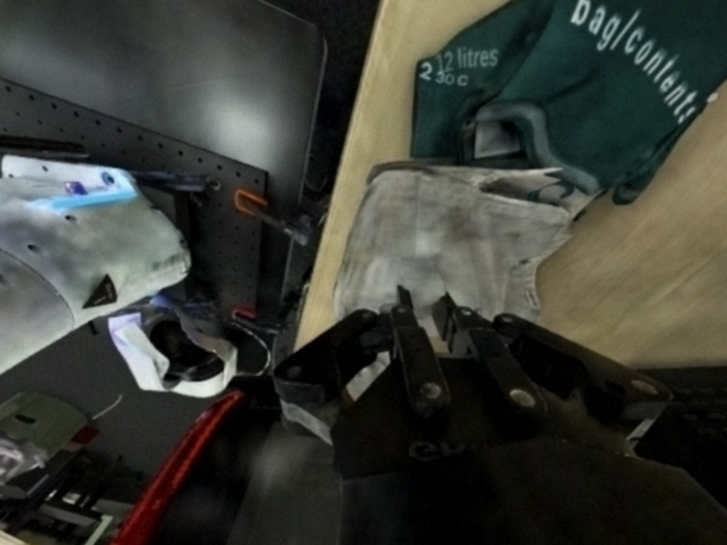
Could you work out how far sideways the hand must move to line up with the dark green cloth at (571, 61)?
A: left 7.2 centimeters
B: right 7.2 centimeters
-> B
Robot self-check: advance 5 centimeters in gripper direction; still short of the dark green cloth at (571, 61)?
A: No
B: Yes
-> A
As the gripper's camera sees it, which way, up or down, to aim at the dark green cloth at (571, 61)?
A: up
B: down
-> A
